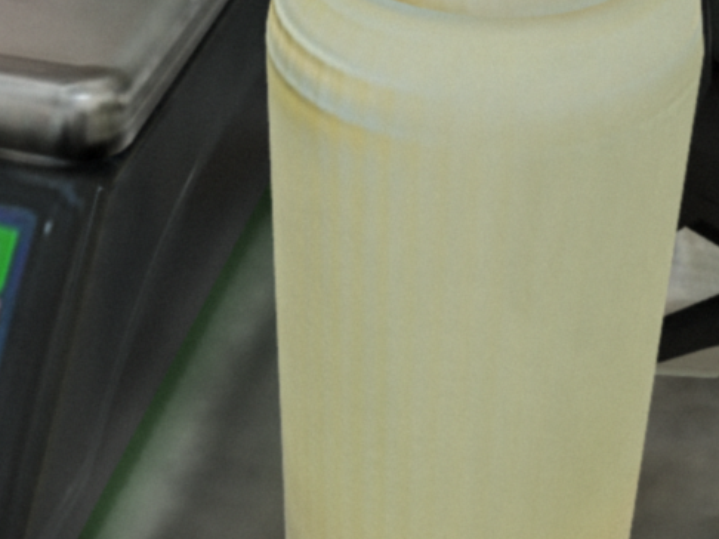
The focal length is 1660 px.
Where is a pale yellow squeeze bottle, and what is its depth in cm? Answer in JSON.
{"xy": [515, 145], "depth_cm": 26.4}
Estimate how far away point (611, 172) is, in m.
0.27
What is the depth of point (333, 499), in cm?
33.3
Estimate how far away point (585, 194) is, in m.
0.27
